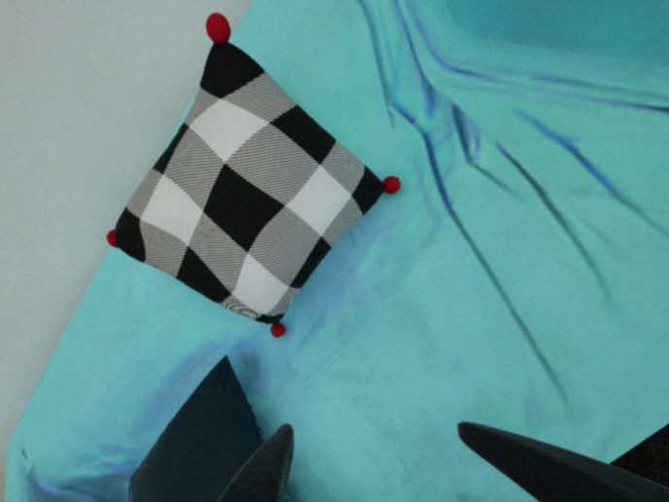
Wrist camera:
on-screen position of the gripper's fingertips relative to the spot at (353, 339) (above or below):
Below
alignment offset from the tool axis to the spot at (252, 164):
Left by 10.6 cm and up by 26.3 cm
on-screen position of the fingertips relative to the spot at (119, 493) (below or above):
Above
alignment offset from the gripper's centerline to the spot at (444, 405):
Right by 17.5 cm and down by 7.8 cm
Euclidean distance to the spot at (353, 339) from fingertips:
38.2 cm
